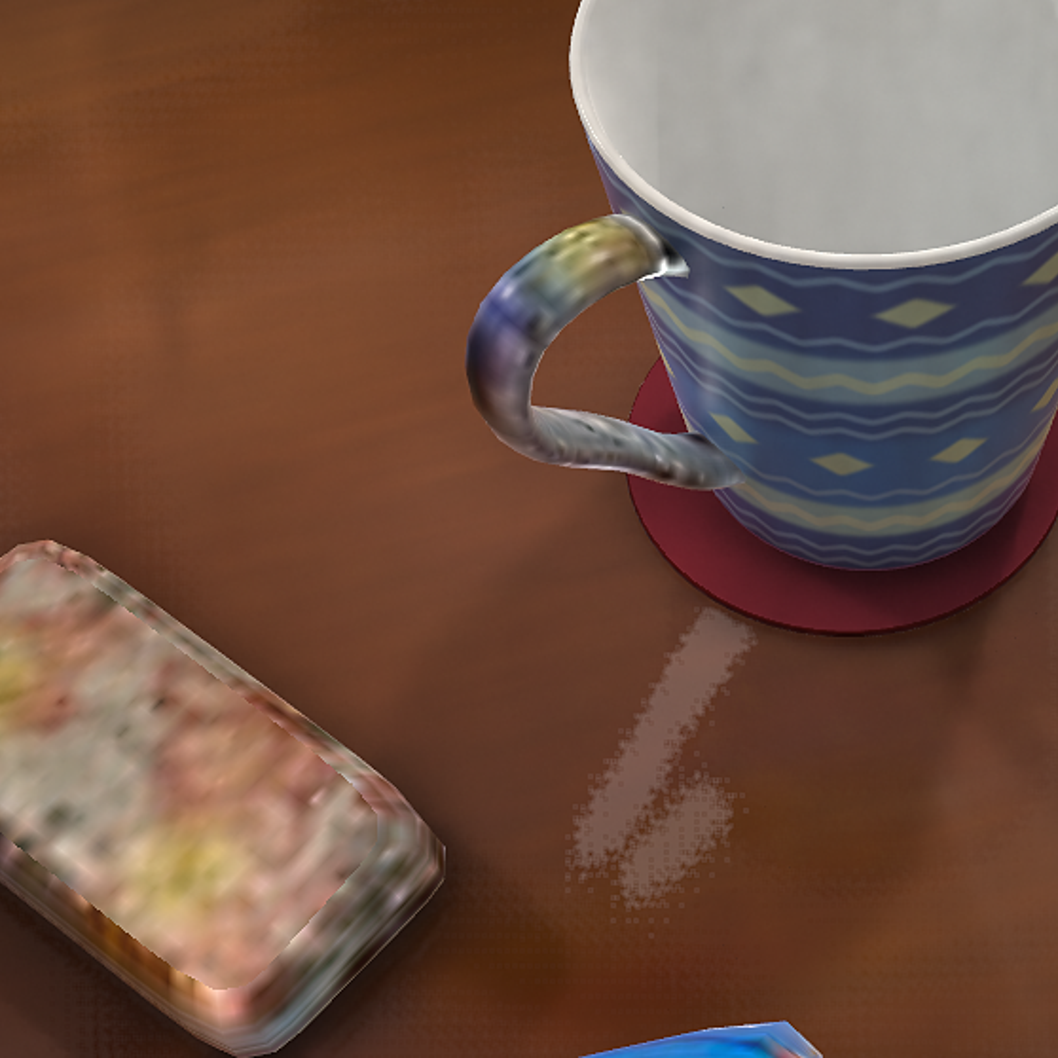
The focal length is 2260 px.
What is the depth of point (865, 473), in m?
0.39
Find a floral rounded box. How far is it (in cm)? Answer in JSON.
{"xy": [181, 886], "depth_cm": 37.7}
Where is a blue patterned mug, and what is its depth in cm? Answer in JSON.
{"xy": [787, 213], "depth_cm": 43.8}
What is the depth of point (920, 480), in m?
0.39
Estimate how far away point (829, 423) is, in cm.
37.3
